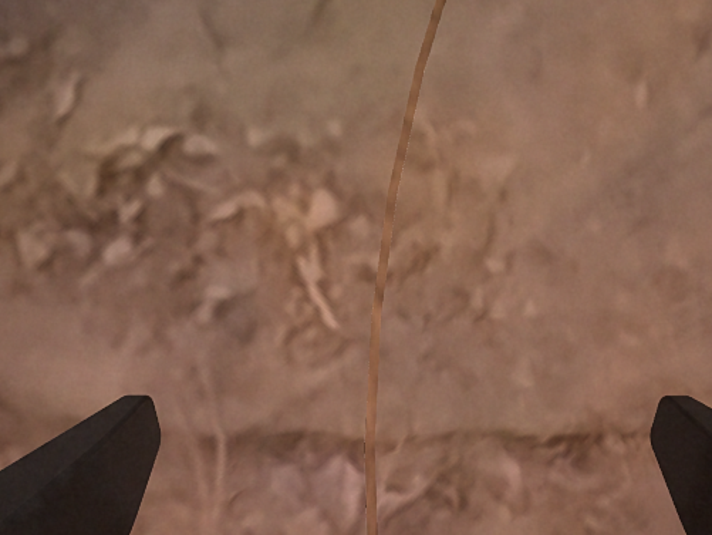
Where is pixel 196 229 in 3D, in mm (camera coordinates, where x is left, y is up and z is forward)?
(79, 19, 262)

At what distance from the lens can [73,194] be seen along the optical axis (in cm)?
26.4

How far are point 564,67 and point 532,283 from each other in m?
0.116

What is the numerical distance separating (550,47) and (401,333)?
0.562ft

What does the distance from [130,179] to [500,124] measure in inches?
7.54

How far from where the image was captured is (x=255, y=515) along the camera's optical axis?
256 millimetres

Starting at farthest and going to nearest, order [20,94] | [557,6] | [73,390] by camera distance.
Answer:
[20,94] → [557,6] → [73,390]

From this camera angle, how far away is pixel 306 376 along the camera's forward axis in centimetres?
25.1

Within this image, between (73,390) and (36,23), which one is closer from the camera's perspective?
(73,390)

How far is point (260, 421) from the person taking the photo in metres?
0.240

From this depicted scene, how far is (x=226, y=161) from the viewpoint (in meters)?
0.267

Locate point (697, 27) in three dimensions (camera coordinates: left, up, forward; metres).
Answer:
(-0.186, 0.130, 0.271)

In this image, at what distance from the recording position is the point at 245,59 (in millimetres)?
282

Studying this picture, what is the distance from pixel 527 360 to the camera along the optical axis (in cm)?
25.4

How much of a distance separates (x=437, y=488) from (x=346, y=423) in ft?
0.188

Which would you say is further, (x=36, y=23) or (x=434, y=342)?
(x=36, y=23)

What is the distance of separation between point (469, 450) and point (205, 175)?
19.3 cm

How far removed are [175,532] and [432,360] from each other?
0.500ft

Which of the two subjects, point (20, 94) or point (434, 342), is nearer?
point (434, 342)

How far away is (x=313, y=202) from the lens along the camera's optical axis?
0.258m

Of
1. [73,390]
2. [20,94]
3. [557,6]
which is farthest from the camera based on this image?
[20,94]

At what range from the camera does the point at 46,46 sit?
31.3cm

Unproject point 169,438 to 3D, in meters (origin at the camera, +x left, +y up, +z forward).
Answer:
(0.088, -0.082, 0.245)
